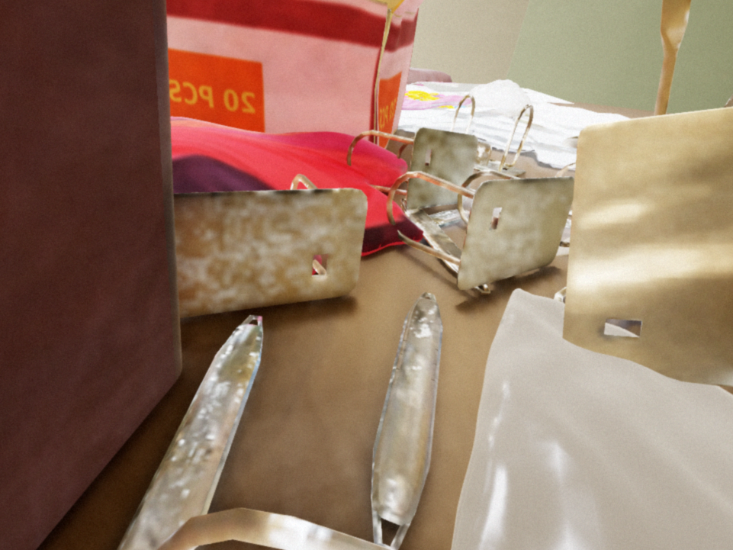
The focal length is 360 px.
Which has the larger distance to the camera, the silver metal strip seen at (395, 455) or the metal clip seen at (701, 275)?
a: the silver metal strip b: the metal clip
b
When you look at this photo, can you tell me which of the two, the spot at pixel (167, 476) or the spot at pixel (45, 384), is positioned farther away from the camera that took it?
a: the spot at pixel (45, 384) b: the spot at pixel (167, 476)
b
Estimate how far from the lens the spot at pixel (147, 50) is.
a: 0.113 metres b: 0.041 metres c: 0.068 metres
c
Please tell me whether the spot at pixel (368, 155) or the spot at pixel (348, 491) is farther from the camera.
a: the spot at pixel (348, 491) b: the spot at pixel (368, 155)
b
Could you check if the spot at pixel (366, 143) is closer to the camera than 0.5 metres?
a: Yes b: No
a
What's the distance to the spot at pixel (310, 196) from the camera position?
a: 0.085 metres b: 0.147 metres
b
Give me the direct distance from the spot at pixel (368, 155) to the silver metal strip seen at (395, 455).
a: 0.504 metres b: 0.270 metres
b
